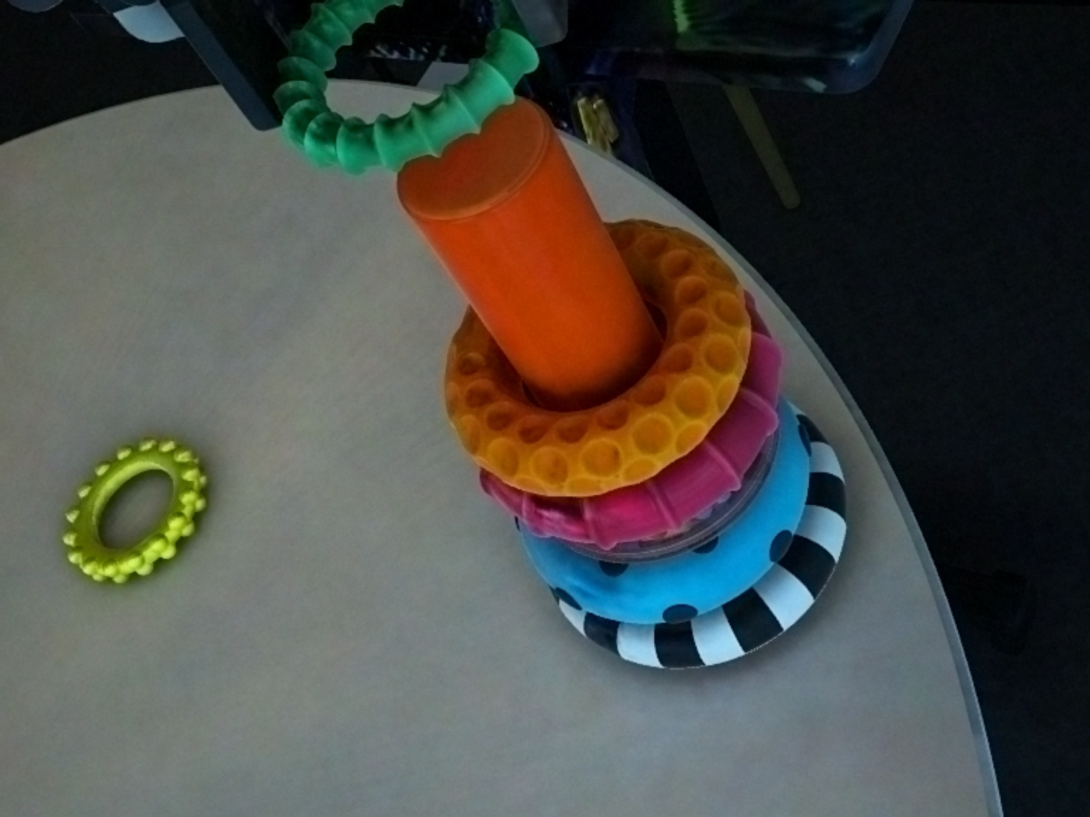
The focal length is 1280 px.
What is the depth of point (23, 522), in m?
0.58
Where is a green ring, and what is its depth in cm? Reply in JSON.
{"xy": [358, 152], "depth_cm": 26.1}
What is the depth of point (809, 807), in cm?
37.9
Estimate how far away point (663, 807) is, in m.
0.40
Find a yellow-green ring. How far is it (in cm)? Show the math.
Pixel: (104, 487)
Edge pixels: (83, 572), (186, 448)
Apparent size = √((186 - 83)² + (572 - 448)²) = 161 px
Physical size ≈ 6.6 cm
Depth = focal length · physical size / apparent size = 1280 · 6.6 / 161 = 52.5 cm
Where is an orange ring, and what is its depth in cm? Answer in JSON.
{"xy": [542, 438], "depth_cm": 33.1}
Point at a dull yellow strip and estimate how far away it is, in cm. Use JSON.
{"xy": [758, 136], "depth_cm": 182.4}
